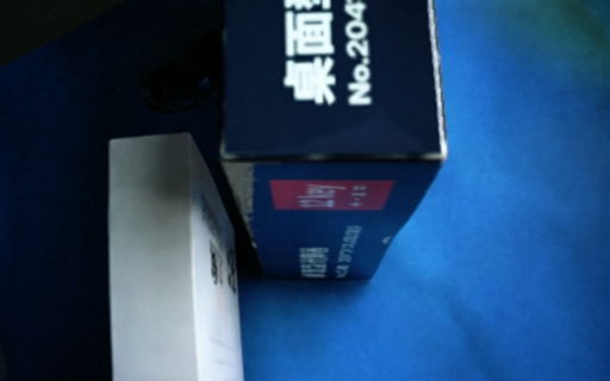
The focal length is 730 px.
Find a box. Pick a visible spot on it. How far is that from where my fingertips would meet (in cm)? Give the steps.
Where the fingertips would meet: at (335, 330), depth: about 7.9 cm
Box: at (287, 108), depth: about 11.5 cm
Ahead = object depth - fingertip depth = 11.5 - 7.9 = 3.6 cm
Right of the fingertips: about -0.6 cm
Down from the fingertips: about -2.8 cm
Distance = sqrt(ahead^2 + right^2 + down^2) = sqrt(3.6^2 + (-0.6)^2 + (-2.8)^2) = 4.6 cm
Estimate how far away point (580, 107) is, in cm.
26.0
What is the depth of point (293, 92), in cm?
11.6
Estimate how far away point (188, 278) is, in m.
0.144
